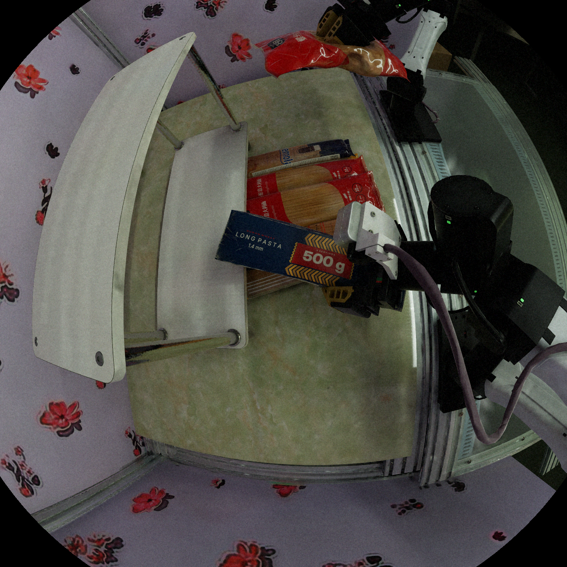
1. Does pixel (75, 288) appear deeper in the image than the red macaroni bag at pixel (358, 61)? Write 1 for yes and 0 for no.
0
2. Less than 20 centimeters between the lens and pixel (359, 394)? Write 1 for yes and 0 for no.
0
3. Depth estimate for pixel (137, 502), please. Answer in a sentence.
The camera's distance to pixel (137, 502) comes out to 29.6 centimeters.
